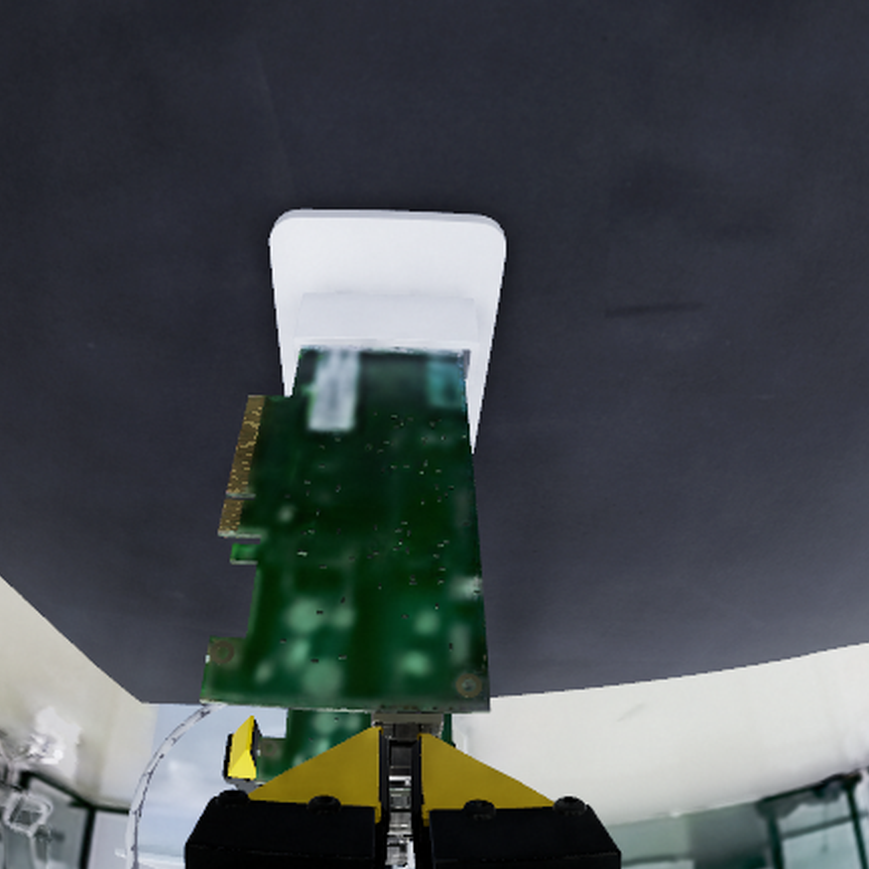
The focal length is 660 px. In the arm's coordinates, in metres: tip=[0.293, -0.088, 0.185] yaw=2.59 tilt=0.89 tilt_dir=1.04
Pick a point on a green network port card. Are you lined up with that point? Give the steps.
Green network port card: at (374, 456)
Going straight down, the gripper lands at: (403, 265)
Offset right in the image ≈ -0.008 m
Offset up in the image ≈ -0.016 m
Image right, in the arm's axes = (cos(yaw), sin(yaw)) = (cos(2.59), sin(2.59)) = (-0.852, 0.524)
Image up, in the arm's axes = (-sin(yaw), cos(yaw)) = (-0.524, -0.852)
Move = offset right * image right + offset up * image up = -0.008 * (-0.852, 0.524) + (-0.016) * (-0.524, -0.852) = (0.015, 0.009) m
Target = tip + move = (0.293, -0.088) + (0.015, 0.009) = (0.308, -0.079) m
Distance to move = sqrt(0.015^2 + 0.009^2) = 0.017 m
Lined up (within 0.02 m)? 0.017 < 0.02, so yes
